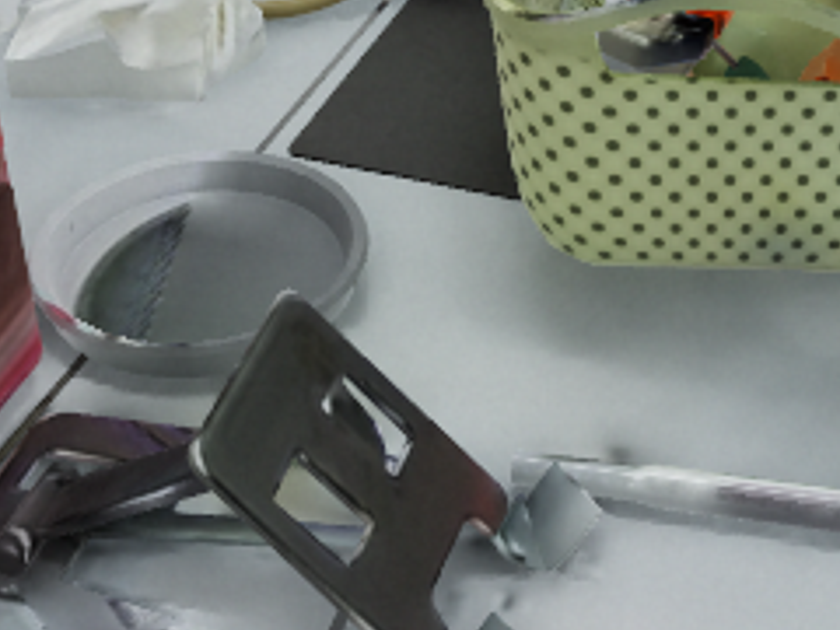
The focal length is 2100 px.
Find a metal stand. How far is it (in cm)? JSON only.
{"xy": [271, 421], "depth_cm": 40.9}
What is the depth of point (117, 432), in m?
0.48
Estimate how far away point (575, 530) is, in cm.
44.8
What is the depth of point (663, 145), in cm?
49.9
